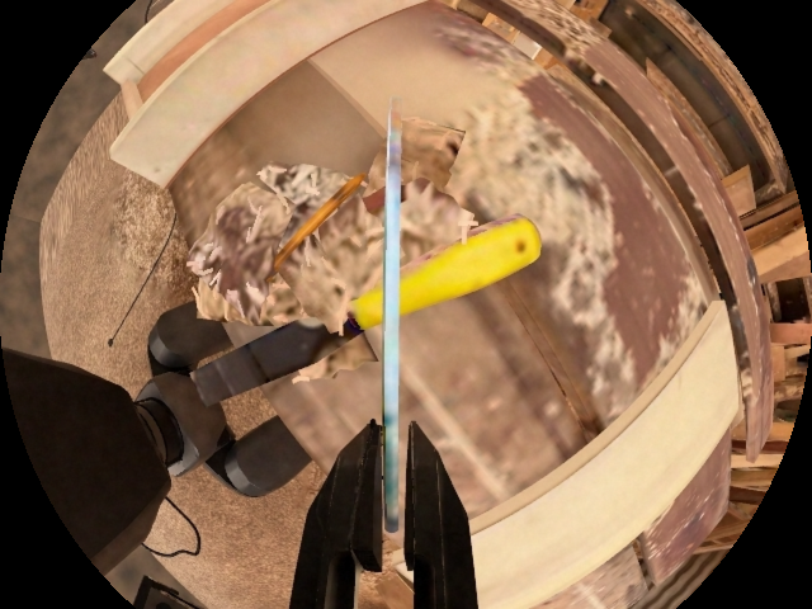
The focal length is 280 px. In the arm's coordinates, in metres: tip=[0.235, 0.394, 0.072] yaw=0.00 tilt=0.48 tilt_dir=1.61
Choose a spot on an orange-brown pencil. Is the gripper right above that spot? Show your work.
Orange-brown pencil: at (350, 184)
Going straight down, the gripper lands at: (400, 379)
Error right in the image ≈ -0.032 m
Error up in the image ≈ 0.126 m
Image right, in the arm's axes = (cos(yaw), sin(yaw)) = (cos(0.00), sin(0.00)) = (1.000, 0.000)
Image up, in the arm's axes = (-sin(yaw), cos(yaw)) = (0.000, 1.000)
Move = error right × image right + error up × image up = -0.032 × (1.000, 0.000) + 0.126 × (0.000, 1.000) = (-0.032, 0.126) m
Target = tip + move = (0.235, 0.394) + (-0.032, 0.126) = (0.203, 0.520) m
Distance to move = √((-0.032)² + 0.126²) = 0.130 m
Lined up (within 0.02 m)? 0.130 ≥ 0.02, so no
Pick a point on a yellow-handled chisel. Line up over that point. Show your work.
Yellow-handled chisel: at (314, 339)
Going straight down, the gripper lands at: (400, 379)
Error right in the image ≈ -0.052 m
Error up in the image ≈ 0.027 m
Image right, in the arm's axes = (cos(yaw), sin(yaw)) = (cos(0.00), sin(0.00)) = (1.000, 0.000)
Image up, in the arm's axes = (-sin(yaw), cos(yaw)) = (0.000, 1.000)
Move = error right × image right + error up × image up = -0.052 × (1.000, 0.000) + 0.027 × (0.000, 1.000) = (-0.052, 0.027) m
Target = tip + move = (0.235, 0.394) + (-0.052, 0.027) = (0.183, 0.421) m
Distance to move = √((-0.052)² + 0.027²) = 0.059 m
Lined up before moving (within 0.02 m)? 0.059 ≥ 0.02, so no
